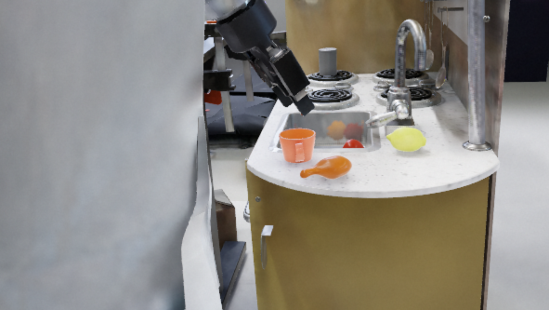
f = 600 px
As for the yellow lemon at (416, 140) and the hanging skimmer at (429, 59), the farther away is the hanging skimmer.
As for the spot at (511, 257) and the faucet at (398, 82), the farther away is the spot at (511, 257).
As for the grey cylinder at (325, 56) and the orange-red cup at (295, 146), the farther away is the grey cylinder.
